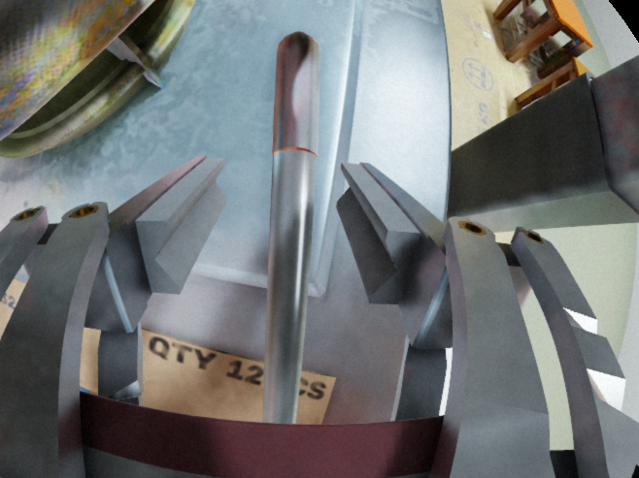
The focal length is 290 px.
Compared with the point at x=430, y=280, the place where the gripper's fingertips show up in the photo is higher.
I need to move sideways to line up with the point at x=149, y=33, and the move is 0.09 metres left.
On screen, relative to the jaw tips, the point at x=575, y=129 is higher.
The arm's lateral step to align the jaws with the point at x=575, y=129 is 0.35 metres right.
